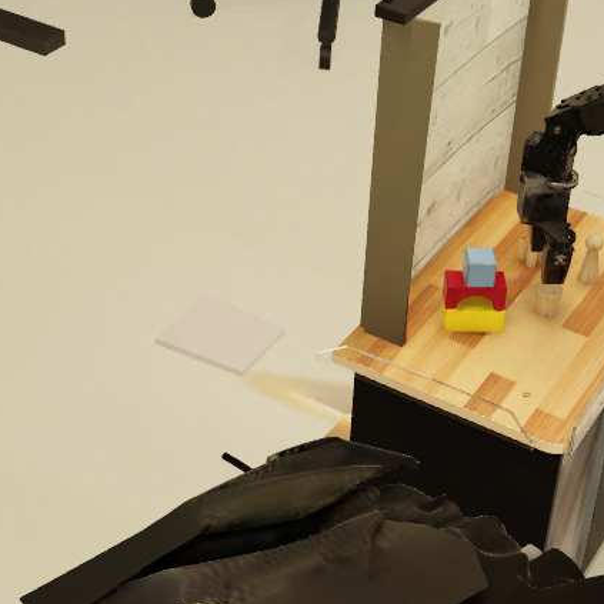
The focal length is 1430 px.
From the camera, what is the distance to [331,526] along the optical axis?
1.235 metres

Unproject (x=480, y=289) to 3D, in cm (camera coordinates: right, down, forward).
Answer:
(17.9, -1.3, 143.1)

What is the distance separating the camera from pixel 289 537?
1.232m

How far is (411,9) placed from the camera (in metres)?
1.234

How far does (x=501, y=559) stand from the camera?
121.5 cm

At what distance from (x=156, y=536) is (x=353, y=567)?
17.0cm

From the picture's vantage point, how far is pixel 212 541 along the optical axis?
1.229 m

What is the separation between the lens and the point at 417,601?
1.161 meters

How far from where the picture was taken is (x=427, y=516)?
125.2cm

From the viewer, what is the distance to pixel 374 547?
3.982ft

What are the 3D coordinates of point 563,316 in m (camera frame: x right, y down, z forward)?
(0.274, 0.015, 1.491)

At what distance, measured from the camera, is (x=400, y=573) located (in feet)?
3.891

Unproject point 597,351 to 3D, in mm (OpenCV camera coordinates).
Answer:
(300, 50, 1445)
